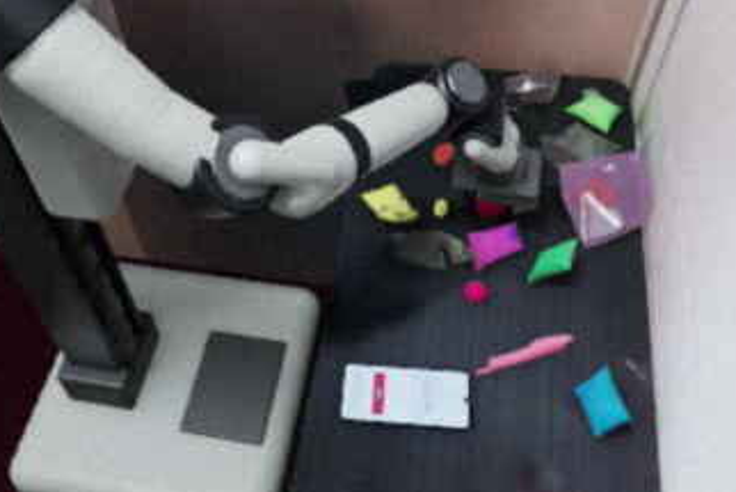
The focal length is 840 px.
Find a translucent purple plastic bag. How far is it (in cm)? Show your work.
Pixel: (625, 188)
Edge pixels: (567, 208), (648, 184)
Size in the image = √((648 − 567)² + (208 − 184)²) = 84 px
Actual size ≈ 10.3 cm
Depth = focal length × actual size ÷ size in the image = 840 × 10.3 ÷ 84 = 103.0 cm
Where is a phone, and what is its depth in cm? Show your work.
Pixel: (430, 392)
Edge pixels: (341, 392), (470, 402)
Size in the image = √((470 − 341)² + (402 − 392)²) = 129 px
Actual size ≈ 14.4 cm
Depth = focal length × actual size ÷ size in the image = 840 × 14.4 ÷ 129 = 93.8 cm
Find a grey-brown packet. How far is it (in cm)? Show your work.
Pixel: (403, 248)
Edge pixels: (384, 250), (473, 250)
Size in the image = 473 − 384 = 89 px
Actual size ≈ 11.0 cm
Depth = focal length × actual size ÷ size in the image = 840 × 11.0 ÷ 89 = 103.8 cm
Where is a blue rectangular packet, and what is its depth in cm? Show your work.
Pixel: (597, 390)
Edge pixels: (590, 377), (613, 427)
Size in the image = √((613 − 590)² + (427 − 377)²) = 55 px
Actual size ≈ 5.7 cm
Depth = focal length × actual size ÷ size in the image = 840 × 5.7 ÷ 55 = 87.1 cm
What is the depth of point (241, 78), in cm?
142.6
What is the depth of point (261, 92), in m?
1.441
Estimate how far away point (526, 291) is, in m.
1.029
